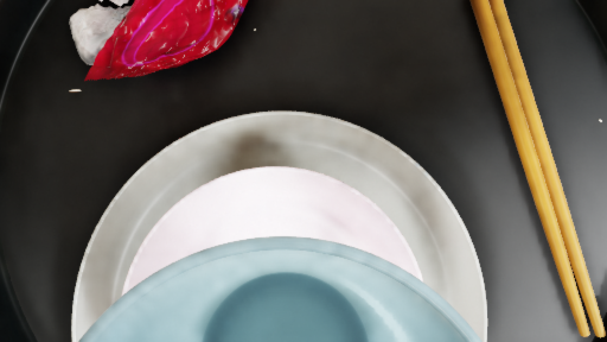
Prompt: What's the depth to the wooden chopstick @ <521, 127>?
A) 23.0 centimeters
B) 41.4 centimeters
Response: A

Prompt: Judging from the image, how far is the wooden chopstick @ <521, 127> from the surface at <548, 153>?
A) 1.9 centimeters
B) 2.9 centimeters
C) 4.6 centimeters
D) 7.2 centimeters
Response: A

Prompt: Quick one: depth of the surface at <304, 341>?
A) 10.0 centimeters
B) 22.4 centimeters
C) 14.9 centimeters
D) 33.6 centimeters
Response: C

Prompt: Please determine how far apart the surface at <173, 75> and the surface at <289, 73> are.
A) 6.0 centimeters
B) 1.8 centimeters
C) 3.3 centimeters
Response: A

